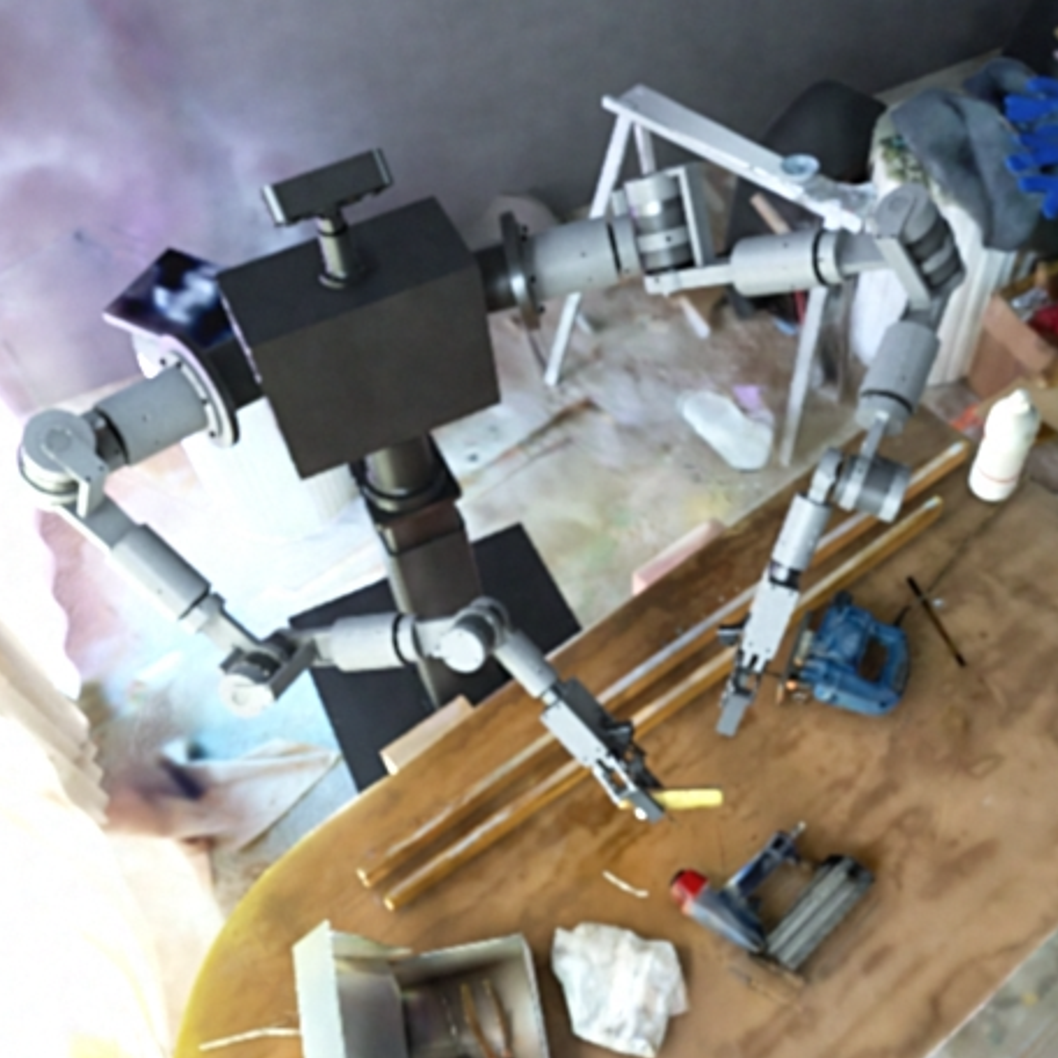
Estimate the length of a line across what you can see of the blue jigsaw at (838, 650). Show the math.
Physical size ≈ 18.5 cm
Opposite edges: (793, 646), (909, 658)
Size in the image = √((909 − 793)² + (658 − 646)²) = 117 px
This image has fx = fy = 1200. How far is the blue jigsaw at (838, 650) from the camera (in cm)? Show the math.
Depth = focal length × physical size / size in the image = 1200 × 18.5 / 117 = 189.7 cm
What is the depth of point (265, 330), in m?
1.532
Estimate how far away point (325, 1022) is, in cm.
144.1
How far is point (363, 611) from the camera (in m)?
2.626
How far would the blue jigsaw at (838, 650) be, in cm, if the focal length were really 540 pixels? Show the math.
Depth = focal length × physical size / size in the image = 540 × 18.5 / 117 = 85.4 cm
